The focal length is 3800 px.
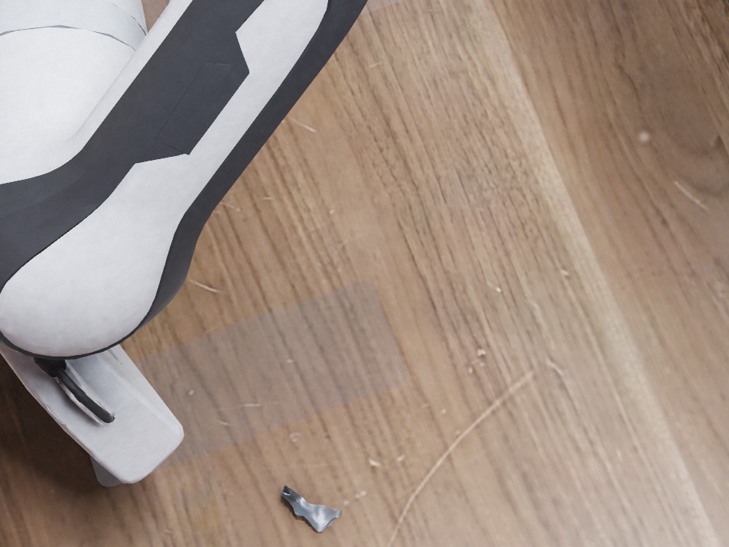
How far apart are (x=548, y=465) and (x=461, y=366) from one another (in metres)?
0.067

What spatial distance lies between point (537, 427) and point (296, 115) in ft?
0.694

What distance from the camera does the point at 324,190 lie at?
1.823 meters

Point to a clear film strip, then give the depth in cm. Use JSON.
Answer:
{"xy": [239, 364], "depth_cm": 178.0}

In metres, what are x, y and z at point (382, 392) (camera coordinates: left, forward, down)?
(-0.009, 1.765, 0.055)

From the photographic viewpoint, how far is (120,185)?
4.814 ft

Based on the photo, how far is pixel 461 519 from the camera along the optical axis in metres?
1.727

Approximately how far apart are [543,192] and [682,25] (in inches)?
4.43

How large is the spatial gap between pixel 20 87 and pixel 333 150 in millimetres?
343

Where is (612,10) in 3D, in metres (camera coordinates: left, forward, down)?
(-0.121, 1.852, -0.128)

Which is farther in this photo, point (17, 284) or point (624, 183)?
point (624, 183)

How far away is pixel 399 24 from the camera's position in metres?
1.865

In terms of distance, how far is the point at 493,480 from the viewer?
173.4 centimetres

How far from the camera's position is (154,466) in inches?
65.59

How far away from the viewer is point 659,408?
1741mm

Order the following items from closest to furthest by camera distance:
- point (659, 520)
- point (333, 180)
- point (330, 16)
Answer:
point (330, 16), point (659, 520), point (333, 180)

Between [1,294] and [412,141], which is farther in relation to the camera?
[412,141]

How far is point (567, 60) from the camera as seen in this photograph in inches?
72.48
